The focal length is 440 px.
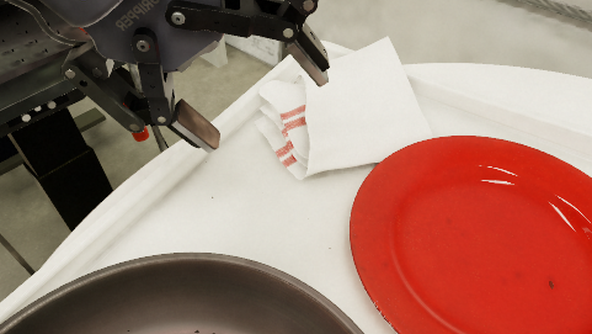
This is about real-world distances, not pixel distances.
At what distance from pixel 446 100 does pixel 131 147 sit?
124.5 cm

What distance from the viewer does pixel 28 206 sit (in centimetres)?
135.1

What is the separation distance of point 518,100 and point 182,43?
0.46 m

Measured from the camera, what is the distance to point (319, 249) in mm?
400

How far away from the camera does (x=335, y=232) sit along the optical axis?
1.353ft

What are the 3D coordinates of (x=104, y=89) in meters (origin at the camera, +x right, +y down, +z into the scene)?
(-0.113, -0.046, 0.260)

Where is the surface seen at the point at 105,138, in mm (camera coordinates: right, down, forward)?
(-670, -100, 1551)

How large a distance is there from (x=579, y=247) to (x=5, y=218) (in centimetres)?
145.7

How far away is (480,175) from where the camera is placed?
0.45 metres

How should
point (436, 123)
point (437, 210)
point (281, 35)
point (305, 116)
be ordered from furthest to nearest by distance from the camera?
point (436, 123)
point (305, 116)
point (437, 210)
point (281, 35)

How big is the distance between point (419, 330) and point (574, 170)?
0.24m

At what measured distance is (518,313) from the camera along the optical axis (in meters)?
0.35

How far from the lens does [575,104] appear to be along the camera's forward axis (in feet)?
1.77

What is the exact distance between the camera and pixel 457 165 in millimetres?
449

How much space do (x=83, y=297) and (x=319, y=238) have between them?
198 mm

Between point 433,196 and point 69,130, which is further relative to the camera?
point 69,130

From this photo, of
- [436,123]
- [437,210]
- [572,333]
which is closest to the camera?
[572,333]

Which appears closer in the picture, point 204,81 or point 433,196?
point 433,196

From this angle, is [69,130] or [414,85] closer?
[414,85]

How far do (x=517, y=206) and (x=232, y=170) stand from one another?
0.944 ft

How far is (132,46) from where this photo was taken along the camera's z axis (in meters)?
0.23

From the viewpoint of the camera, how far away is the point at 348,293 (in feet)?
1.21

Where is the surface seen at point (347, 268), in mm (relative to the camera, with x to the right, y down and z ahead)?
(45, 89, 387)
